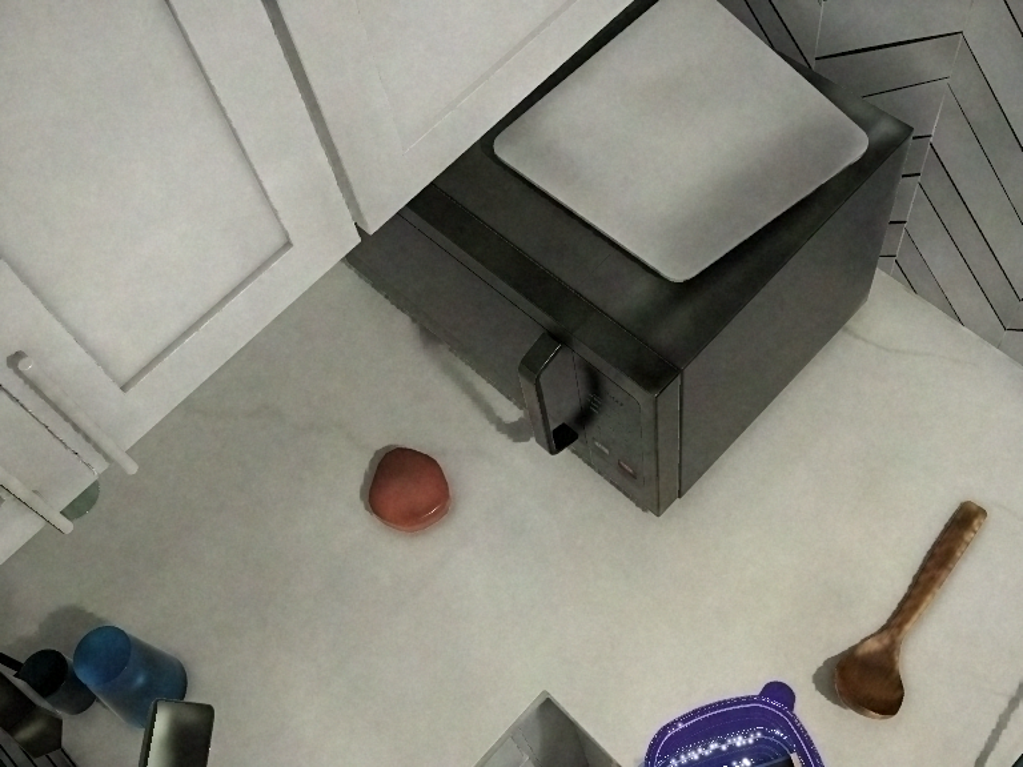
So how far away from us is the blue cup in this picture?
a: 1.160 metres b: 0.564 metres c: 0.274 metres
a
More than 0.2 metres wide: is that true of the small red tub?
a: Yes b: No
b
Is the small red tub or the tray the nearer one?
a: the small red tub b: the tray
b
The dark wooden ladle — depth?
a: 1.157 metres b: 1.680 metres
a
